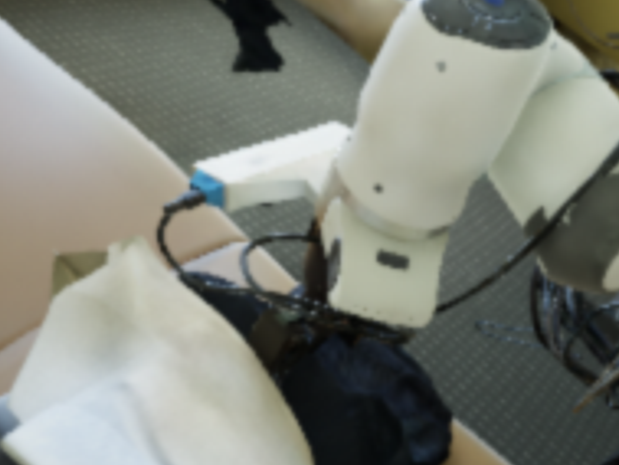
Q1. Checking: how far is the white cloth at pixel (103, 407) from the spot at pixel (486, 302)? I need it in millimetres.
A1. About 1364 mm.

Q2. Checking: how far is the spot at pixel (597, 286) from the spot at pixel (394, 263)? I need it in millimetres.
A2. About 124 mm.

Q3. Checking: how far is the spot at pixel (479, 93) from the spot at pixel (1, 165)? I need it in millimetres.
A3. About 608 mm.

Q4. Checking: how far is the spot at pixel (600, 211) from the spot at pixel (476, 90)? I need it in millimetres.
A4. About 95 mm.

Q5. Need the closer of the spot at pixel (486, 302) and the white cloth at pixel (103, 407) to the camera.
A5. The white cloth at pixel (103, 407).

